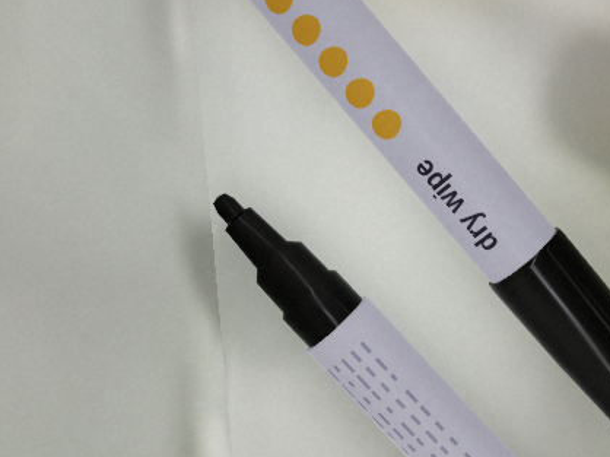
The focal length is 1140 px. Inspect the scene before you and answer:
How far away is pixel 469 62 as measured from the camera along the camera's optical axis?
0.233 meters

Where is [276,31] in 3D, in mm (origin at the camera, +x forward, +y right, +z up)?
(225, -5, 38)

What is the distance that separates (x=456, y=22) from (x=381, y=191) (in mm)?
37

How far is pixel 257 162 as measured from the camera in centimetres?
23.8

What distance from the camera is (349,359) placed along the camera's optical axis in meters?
0.224

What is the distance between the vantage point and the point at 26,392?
0.571ft

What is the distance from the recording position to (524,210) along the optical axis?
0.220 m

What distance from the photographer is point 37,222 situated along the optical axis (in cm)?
17.7

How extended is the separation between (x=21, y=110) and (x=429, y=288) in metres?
0.098

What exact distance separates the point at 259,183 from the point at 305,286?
0.026 metres

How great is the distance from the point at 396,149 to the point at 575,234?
0.044 metres

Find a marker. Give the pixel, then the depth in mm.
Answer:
(421, 405), 224 mm

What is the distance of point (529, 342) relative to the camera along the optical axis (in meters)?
0.238

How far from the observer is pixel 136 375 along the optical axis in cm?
20.4

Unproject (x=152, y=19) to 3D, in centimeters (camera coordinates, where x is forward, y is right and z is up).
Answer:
(21.5, -2.8, 3.8)
